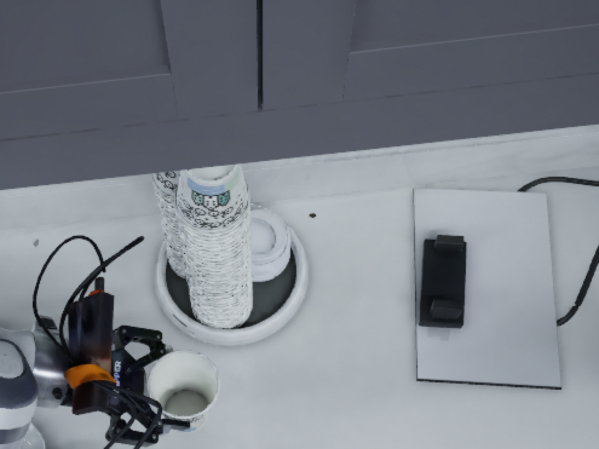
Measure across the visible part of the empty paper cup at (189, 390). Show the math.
Real size ≈ 9.4 cm
Opposite edges: (161, 357), (209, 414)
Size in pixels = sqrt((209 - 161)^2 + (414 - 357)^2) = 75 px
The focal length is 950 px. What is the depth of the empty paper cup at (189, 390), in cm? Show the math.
Depth = focal length * real size / size in pixels = 950 * 9.4 / 75 = 119.1 cm
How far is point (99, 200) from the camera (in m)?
1.433
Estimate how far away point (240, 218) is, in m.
1.105
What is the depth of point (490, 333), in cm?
136.2
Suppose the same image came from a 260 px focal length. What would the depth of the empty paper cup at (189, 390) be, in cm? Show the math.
Depth = focal length * real size / size in pixels = 260 * 9.4 / 75 = 32.6 cm
